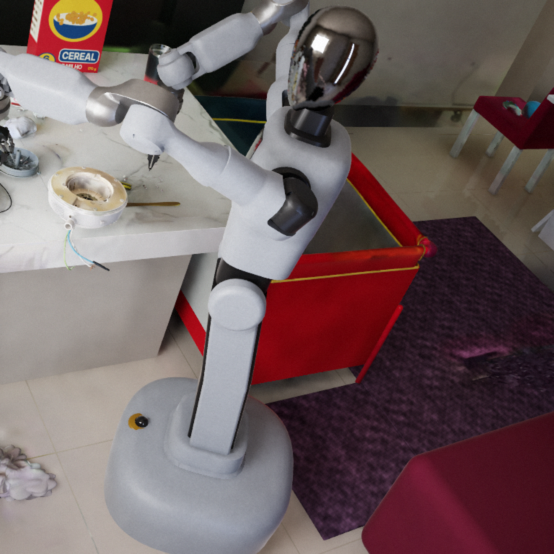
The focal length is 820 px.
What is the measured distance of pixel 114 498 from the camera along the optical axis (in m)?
2.361

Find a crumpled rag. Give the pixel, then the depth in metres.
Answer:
[16,476], 2.454 metres

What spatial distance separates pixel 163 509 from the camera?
7.491ft

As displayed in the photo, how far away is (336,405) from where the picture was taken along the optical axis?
3.174 meters

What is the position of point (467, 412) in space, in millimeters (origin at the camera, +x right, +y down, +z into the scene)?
(792, 563, 3405)

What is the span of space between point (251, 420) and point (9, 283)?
858mm

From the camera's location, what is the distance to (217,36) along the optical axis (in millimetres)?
2121

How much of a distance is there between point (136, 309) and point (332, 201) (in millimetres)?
1195

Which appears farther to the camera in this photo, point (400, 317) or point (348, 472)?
point (400, 317)

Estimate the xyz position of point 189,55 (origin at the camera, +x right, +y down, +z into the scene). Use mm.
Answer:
(-230, -580, 2144)

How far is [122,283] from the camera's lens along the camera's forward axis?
2695 mm

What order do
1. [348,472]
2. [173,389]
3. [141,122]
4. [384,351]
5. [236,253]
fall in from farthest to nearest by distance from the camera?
[384,351] > [348,472] > [173,389] > [236,253] > [141,122]

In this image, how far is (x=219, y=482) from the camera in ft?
7.801

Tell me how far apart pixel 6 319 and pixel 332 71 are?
1.400 meters

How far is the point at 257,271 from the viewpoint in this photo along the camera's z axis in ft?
6.488

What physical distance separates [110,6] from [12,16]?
1.168 m

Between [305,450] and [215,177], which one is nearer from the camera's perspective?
[215,177]

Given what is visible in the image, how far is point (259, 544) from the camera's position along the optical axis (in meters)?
2.416
